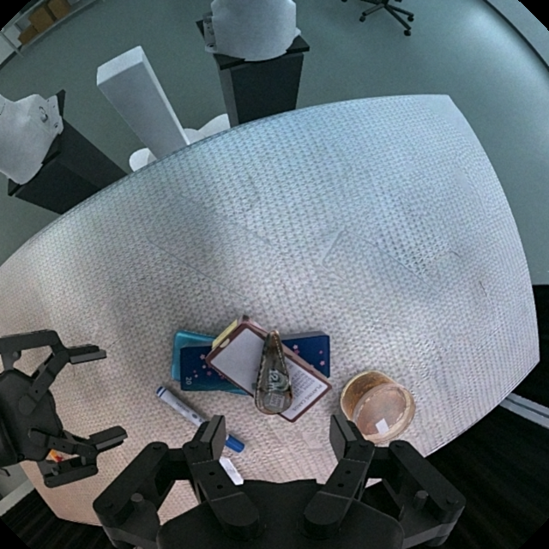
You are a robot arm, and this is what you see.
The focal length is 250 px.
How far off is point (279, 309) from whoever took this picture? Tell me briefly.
The distance from the camera to point (279, 309) is 308 mm.
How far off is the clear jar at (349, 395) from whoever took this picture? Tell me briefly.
The distance from the camera to the clear jar at (349, 395) is 277 mm.
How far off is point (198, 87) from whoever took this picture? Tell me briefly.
The distance from the camera to point (198, 87) is 1028 mm.
